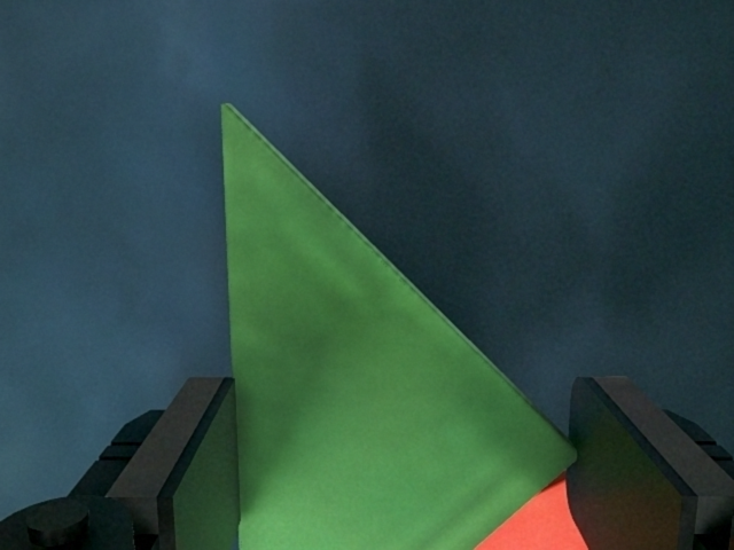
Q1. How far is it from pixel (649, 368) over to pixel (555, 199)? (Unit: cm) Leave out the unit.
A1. 3.9

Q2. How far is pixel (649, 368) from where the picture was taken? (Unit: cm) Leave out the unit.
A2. 14.1

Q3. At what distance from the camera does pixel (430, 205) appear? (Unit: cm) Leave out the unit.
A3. 13.4

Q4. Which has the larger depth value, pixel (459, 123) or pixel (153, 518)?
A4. pixel (459, 123)

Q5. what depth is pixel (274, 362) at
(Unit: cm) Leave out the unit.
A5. 10.1

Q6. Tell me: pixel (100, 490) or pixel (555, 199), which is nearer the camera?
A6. pixel (100, 490)

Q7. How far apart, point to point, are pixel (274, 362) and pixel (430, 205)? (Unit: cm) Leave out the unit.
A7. 4.9

